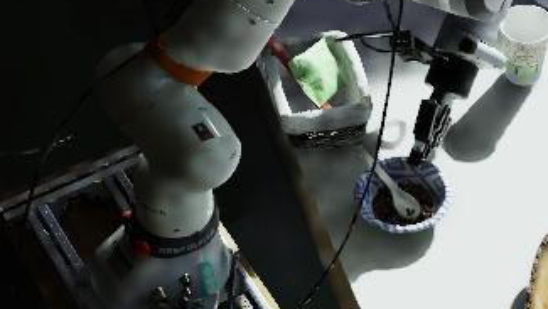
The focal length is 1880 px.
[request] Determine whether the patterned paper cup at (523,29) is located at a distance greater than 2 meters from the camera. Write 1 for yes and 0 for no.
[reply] 1
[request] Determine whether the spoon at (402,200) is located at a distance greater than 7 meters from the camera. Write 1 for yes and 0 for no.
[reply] 0
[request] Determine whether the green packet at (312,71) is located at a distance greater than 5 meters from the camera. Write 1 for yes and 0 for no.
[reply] 0
